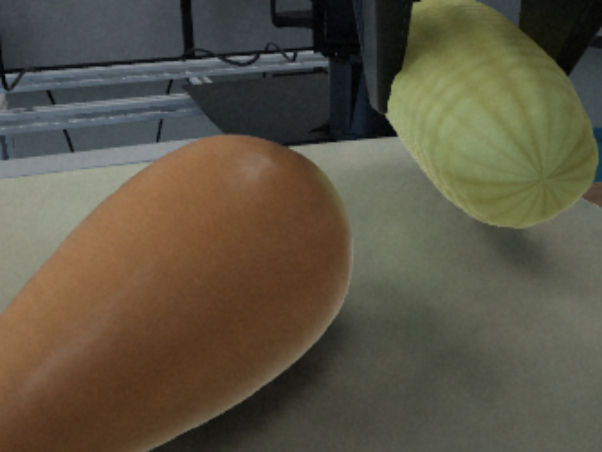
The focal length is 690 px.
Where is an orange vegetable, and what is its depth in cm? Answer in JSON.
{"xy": [228, 298], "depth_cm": 7.1}
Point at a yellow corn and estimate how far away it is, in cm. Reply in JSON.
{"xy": [473, 67], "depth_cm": 11.4}
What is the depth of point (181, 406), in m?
0.069
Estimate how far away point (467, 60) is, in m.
0.117
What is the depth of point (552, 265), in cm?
12.3
